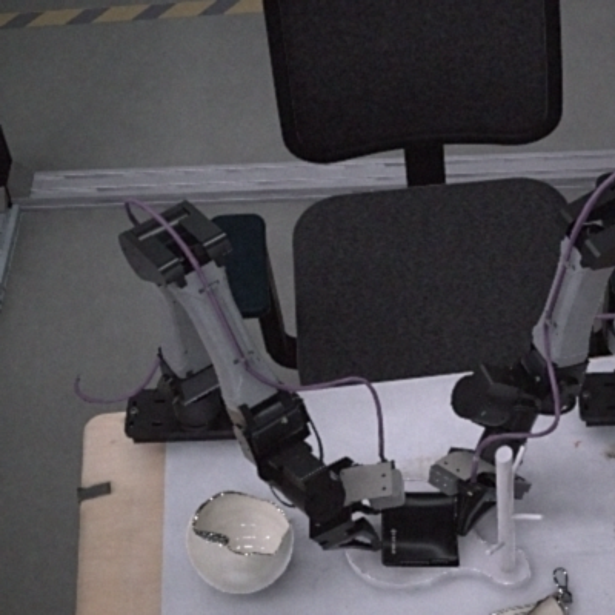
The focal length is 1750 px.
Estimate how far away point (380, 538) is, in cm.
229.0
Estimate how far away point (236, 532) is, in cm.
230.3
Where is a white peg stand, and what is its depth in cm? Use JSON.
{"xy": [491, 565], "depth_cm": 225.8}
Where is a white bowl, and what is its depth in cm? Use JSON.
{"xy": [262, 545], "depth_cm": 229.6}
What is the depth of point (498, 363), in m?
2.752
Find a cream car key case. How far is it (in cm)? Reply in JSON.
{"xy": [543, 608], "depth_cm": 220.0}
